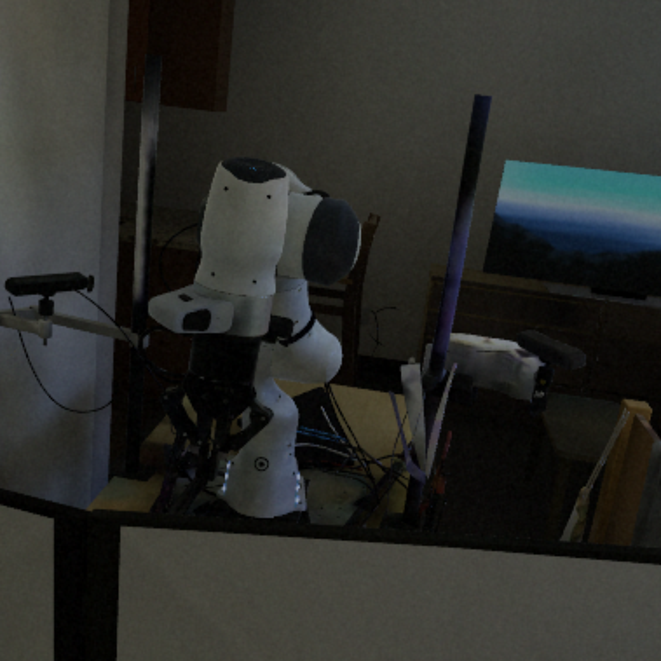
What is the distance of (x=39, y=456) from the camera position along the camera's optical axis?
97.04 inches

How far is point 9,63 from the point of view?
200.8 centimetres

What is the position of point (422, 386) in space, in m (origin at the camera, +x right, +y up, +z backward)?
(0.189, -0.117, -1.740)

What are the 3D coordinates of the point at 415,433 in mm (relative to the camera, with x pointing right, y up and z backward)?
(177, -216, -1752)

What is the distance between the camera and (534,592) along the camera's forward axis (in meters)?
0.560

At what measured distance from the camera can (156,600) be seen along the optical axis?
0.547 meters

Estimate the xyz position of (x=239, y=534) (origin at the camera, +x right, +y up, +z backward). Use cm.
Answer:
(-5.9, -13.3, -54.4)

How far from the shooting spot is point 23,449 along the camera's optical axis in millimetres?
2348

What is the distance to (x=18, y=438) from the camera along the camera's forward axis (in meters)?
2.305

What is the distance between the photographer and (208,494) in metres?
1.834

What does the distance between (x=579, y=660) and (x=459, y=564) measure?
107mm

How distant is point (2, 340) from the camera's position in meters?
2.140

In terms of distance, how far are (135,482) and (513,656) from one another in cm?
143.5

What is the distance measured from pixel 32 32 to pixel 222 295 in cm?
152.4

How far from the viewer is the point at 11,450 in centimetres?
227.0
